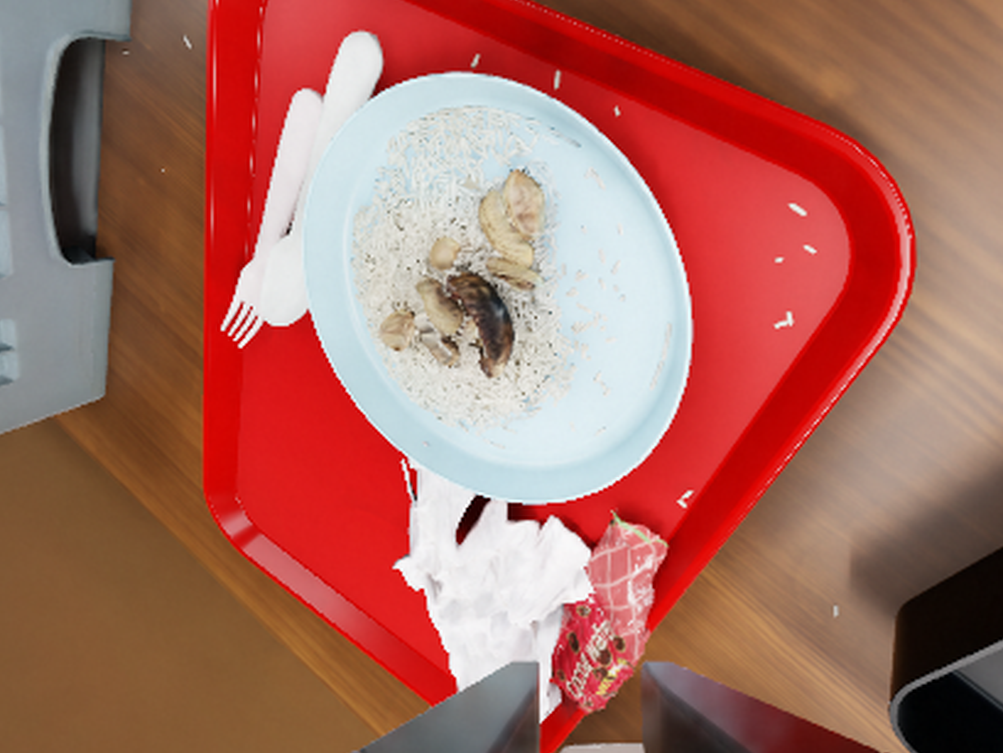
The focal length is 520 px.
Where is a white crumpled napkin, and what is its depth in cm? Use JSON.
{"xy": [538, 570], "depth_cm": 26.1}
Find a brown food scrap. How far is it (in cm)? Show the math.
Position in the image: (479, 293)
Opposite edges: (460, 274), (505, 365)
Size in the image = √((505 - 460)² + (365 - 274)²) = 102 px
Actual size ≈ 4.2 cm
Depth = focal length · actual size / size in the image = 520 · 4.2 / 102 = 21.4 cm
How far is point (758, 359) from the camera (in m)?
0.198
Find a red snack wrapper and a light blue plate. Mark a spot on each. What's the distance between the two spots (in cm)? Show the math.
Red snack wrapper: at (621, 567), depth ≈ 24.8 cm
Light blue plate: at (653, 305), depth ≈ 20.5 cm
Offset across the image ≈ 12.3 cm
Depth offset = 24.8 - 20.5 = 4.3 cm
Straight-line distance = √(offset across the image² + depth offset²) = √(12.3² + 4.3²) = 13.0 cm
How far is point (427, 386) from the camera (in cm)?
26.4
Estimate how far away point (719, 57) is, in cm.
17.4
